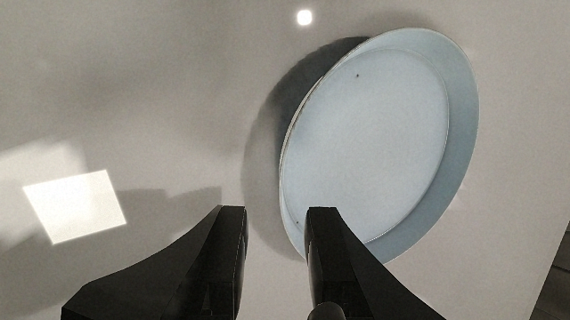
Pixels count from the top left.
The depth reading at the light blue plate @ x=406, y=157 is 220mm.
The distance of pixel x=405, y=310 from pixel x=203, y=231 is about 62mm.
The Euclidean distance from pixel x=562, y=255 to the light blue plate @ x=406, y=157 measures 724mm.
